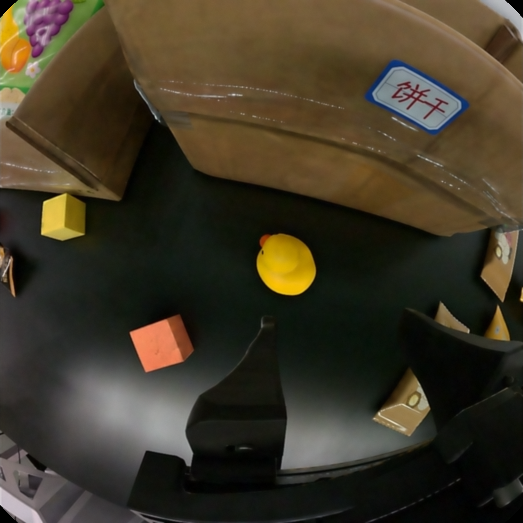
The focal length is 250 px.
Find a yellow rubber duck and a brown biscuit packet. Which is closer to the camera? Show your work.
Yellow rubber duck: pixel (285, 259), depth ≈ 16.8 cm
Brown biscuit packet: pixel (496, 254), depth ≈ 20.5 cm
Depths: 16.8 < 20.5
Closer: yellow rubber duck
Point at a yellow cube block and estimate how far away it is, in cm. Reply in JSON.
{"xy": [65, 224], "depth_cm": 17.2}
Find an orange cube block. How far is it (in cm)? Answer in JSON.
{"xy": [171, 349], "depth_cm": 16.6}
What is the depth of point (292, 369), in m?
0.201
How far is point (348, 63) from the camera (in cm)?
6.3
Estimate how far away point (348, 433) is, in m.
0.196
